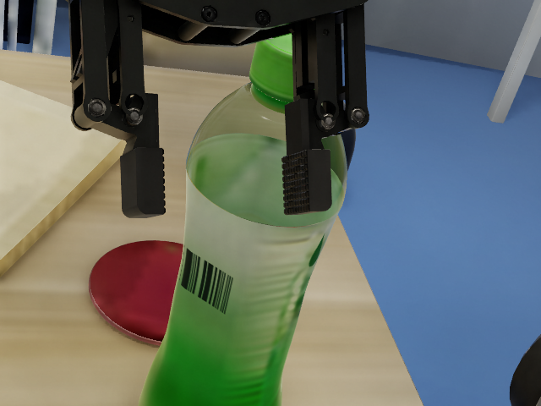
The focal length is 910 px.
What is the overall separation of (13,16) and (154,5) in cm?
197.3

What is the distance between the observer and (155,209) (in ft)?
0.81

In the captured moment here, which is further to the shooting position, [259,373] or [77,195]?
[77,195]

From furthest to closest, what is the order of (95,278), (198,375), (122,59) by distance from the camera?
(95,278) > (198,375) > (122,59)

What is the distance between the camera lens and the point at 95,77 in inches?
9.54

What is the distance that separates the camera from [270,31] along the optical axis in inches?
11.17

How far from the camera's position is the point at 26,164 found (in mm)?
568

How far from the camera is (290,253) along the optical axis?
0.34 metres

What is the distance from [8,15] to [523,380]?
6.087 feet

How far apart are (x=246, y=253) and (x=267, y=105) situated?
0.06 m

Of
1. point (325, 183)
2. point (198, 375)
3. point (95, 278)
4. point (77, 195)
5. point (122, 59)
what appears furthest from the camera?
point (77, 195)

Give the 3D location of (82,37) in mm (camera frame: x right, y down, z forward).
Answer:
(-50, -44, 242)

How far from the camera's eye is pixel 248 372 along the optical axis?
38.0 cm

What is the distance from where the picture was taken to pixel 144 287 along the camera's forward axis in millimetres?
516

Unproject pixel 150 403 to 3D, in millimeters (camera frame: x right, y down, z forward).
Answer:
(-53, 90, 405)

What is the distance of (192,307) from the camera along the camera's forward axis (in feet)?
1.21

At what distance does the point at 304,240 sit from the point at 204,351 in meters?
0.07

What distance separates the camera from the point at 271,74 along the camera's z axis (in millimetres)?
319

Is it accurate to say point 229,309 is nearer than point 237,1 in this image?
No

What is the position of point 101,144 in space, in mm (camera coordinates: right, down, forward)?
(-113, -39, 605)

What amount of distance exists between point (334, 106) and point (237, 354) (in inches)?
5.47

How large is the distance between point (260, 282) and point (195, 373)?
0.196 feet
